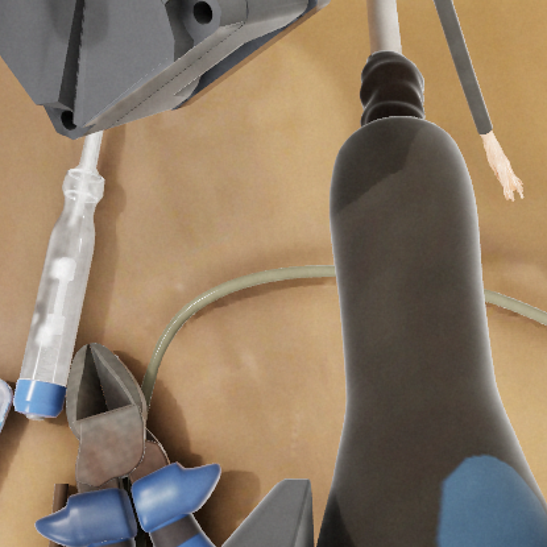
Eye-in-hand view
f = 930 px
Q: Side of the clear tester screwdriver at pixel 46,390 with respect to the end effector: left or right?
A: From what I can see, left.
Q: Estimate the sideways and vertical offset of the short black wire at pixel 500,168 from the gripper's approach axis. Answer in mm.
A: The in-plane displacement from the gripper axis to the short black wire at pixel 500,168 amounts to 25 mm to the right and 21 mm down.
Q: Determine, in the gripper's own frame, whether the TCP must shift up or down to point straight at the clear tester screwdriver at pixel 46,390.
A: In the gripper frame, the vertical direction toward the clear tester screwdriver at pixel 46,390 is down.
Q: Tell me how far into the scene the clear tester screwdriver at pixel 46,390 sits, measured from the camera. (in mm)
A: Maybe 262 mm.
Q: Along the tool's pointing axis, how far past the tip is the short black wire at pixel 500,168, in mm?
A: About 161 mm along the axis.
